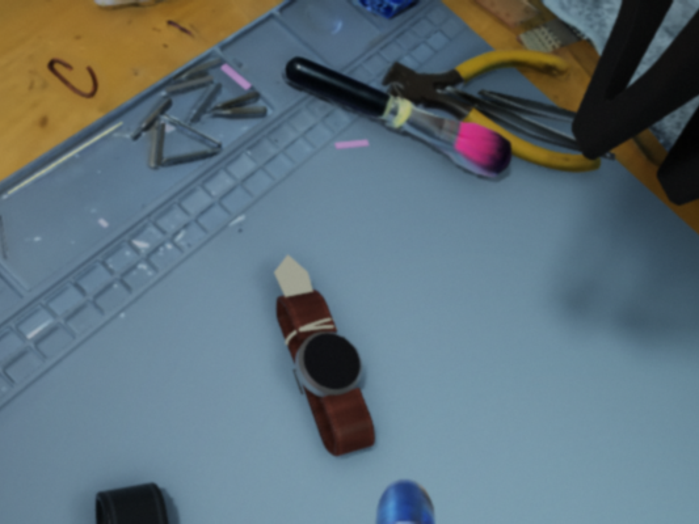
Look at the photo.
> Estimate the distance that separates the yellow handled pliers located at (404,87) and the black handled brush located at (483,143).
about 5.3 cm
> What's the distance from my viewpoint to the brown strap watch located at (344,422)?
about 39.0 cm
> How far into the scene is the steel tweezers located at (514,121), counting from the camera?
about 52.0 cm
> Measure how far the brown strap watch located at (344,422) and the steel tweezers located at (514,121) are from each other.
about 21.1 cm
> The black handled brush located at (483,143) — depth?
about 48.2 cm
